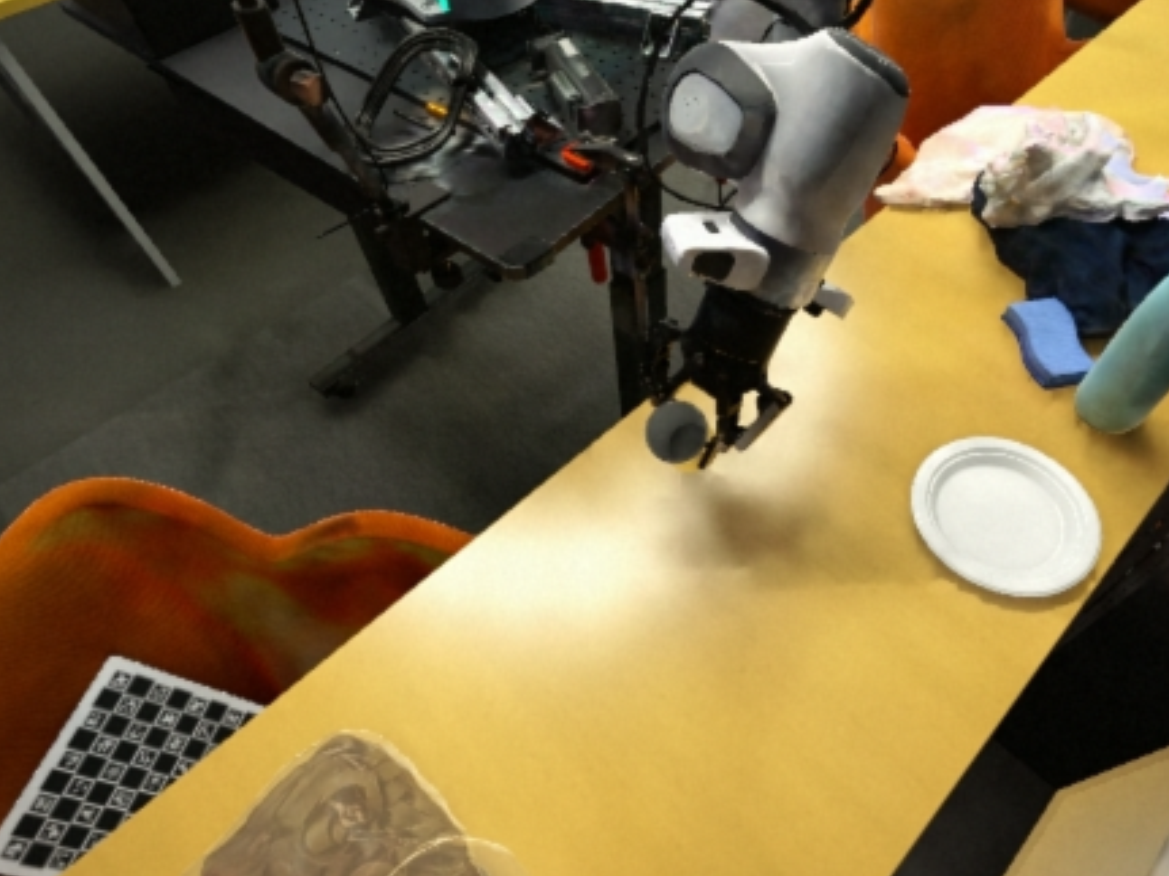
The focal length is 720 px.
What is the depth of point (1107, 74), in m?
1.16
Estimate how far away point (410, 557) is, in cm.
82.6
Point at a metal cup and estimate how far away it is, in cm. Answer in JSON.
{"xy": [671, 443], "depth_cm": 72.4}
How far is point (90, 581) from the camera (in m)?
0.74
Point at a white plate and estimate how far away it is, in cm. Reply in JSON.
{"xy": [975, 494], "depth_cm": 72.9}
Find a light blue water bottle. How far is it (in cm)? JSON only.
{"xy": [1140, 375], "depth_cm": 68.9}
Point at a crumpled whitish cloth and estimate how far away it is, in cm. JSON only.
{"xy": [1037, 166], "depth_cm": 84.7}
